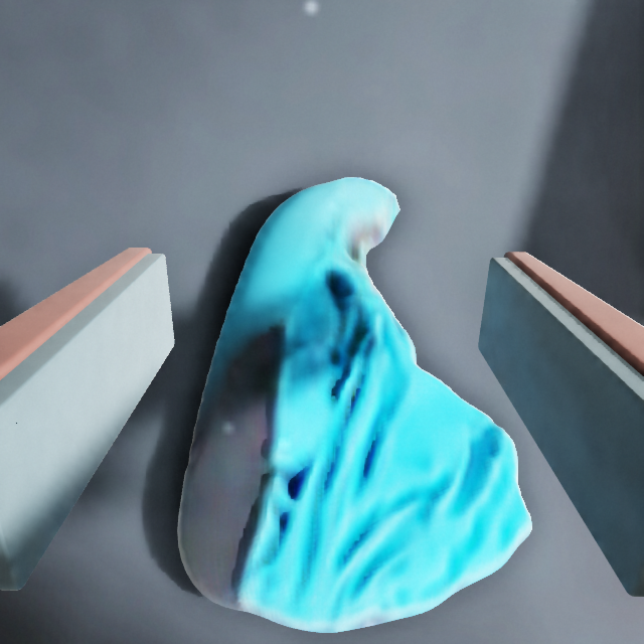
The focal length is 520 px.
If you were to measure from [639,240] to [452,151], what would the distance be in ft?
0.188

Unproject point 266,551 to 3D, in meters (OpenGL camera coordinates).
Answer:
(-0.014, -0.056, -0.129)

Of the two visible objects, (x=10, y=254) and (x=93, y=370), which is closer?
(x=93, y=370)

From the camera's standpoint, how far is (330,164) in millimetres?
145

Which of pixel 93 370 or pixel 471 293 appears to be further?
pixel 471 293

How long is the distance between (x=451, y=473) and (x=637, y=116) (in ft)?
0.359

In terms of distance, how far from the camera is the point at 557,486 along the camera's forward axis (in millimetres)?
147

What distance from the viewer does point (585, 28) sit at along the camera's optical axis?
0.470 feet

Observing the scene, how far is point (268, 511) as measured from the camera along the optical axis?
0.421ft

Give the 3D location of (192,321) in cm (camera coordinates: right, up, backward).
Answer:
(-3.6, 0.0, -14.7)

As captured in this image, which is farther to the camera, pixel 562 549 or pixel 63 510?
pixel 562 549

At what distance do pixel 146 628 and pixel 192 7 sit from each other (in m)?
0.175

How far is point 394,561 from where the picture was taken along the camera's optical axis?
0.128 m

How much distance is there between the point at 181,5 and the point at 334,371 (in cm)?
10.9

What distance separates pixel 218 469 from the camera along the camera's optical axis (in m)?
0.132

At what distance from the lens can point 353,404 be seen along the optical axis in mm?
132

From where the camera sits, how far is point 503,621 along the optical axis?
0.487 ft
